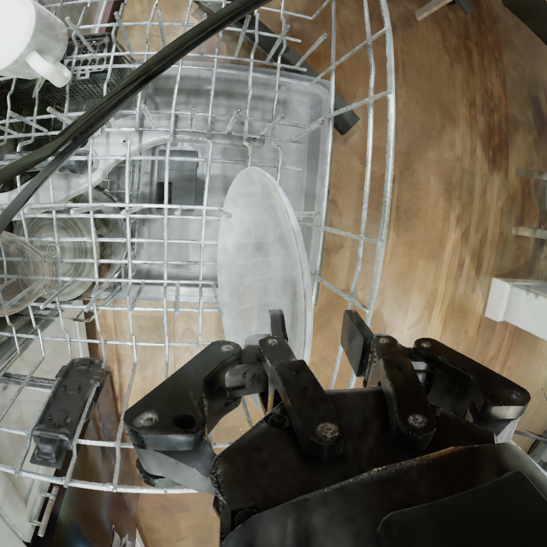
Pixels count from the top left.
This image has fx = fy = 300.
The white mug seen at (14, 21) appears at a camera distance of 125 mm.
The camera is separated from point (165, 146) by 646 mm.
Weighing point (109, 292) against point (159, 433) for camera distance, the nearer is point (159, 433).
